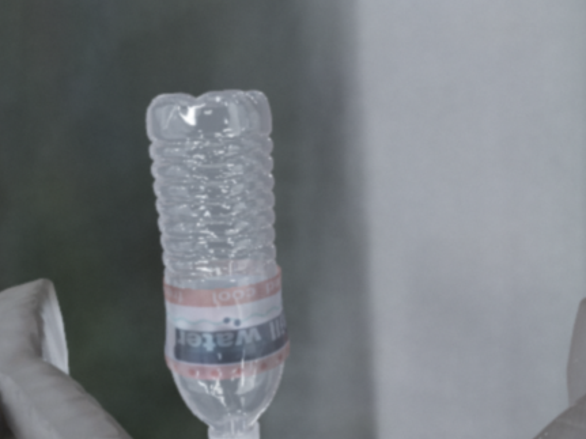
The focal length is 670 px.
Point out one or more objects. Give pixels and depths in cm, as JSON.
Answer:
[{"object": "clear water bottle", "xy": [214, 227], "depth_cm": 32.8}]

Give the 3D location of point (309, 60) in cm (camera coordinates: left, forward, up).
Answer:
(-0.9, 36.0, 8.5)

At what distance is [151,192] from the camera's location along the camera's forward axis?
405 mm

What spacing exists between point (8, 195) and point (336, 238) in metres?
0.217

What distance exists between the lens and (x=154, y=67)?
390 mm

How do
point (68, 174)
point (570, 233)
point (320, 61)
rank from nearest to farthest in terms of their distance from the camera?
1. point (570, 233)
2. point (320, 61)
3. point (68, 174)

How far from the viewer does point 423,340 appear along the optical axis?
1.208ft

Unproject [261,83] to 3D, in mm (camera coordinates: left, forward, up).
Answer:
(17, 371, 74)

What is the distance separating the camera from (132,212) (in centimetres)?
41.1

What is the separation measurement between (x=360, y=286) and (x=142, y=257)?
0.450 ft

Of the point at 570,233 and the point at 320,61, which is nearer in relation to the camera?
the point at 570,233

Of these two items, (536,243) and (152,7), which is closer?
(536,243)

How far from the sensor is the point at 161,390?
429 mm

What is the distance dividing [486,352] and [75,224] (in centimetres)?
25.9

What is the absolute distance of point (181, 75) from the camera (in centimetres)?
38.5

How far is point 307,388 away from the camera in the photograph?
396mm

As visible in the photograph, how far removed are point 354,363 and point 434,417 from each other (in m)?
0.054

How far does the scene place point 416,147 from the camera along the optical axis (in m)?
0.351
